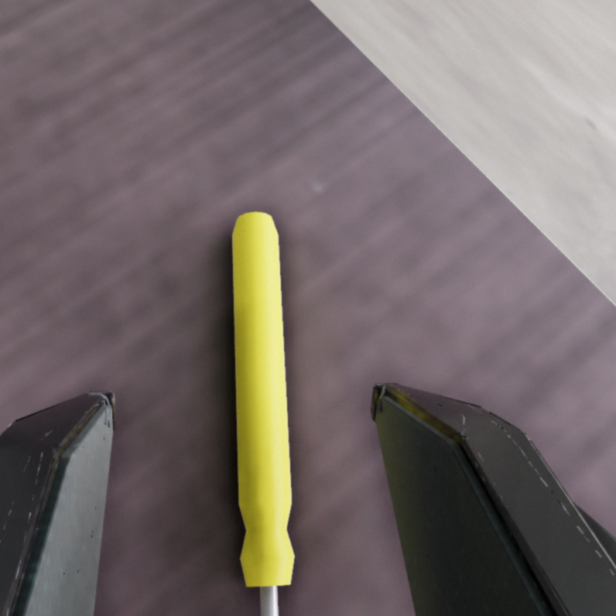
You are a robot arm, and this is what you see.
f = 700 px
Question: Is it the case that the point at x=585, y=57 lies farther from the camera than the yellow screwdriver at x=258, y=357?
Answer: yes

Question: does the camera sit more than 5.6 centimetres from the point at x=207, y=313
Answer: yes

